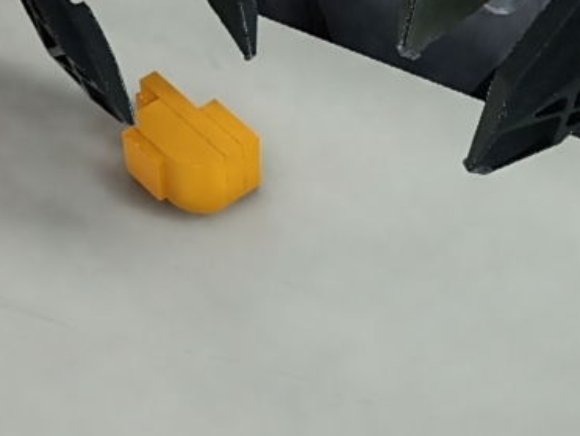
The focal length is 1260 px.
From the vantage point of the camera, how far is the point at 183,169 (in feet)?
1.761

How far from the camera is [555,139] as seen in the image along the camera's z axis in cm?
29.0

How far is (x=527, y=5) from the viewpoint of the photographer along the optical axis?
0.762 metres

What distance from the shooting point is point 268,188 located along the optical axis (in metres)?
0.571

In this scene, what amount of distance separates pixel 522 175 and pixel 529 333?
0.095 metres

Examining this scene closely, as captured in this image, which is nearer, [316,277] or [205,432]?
[205,432]

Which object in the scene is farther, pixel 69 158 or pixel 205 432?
pixel 69 158

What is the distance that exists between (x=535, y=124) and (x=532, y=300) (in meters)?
0.252

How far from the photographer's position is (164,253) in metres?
0.540

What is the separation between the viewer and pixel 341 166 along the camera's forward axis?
1.914 feet

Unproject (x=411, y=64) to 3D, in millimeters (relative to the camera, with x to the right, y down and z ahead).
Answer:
(75, -95, 783)

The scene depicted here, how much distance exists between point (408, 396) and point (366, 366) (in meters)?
0.022

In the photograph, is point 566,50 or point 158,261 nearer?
point 566,50

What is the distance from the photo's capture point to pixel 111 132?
23.27 inches

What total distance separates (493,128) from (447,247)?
10.68 inches

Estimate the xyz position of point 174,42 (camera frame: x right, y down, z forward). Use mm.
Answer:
(-58, -88, 639)

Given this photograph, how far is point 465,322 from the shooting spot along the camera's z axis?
20.57 inches

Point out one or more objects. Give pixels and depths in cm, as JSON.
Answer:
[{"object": "orange block", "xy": [194, 157], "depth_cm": 53.7}]
